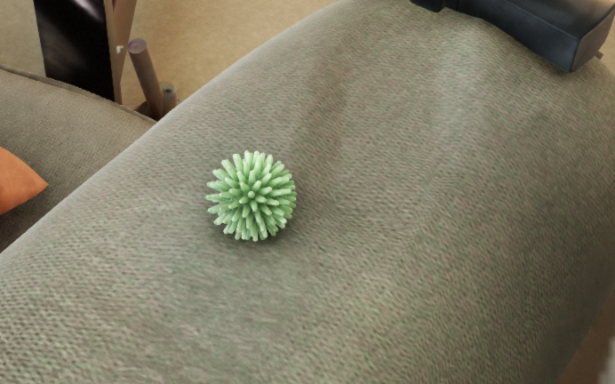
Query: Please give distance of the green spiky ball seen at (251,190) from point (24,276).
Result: Approx. 108 millimeters.
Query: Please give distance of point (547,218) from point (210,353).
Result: Approx. 203 millimeters.
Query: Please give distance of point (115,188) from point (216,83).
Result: Approx. 112 millimeters.
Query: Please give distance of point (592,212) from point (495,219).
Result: Approx. 80 millimeters.
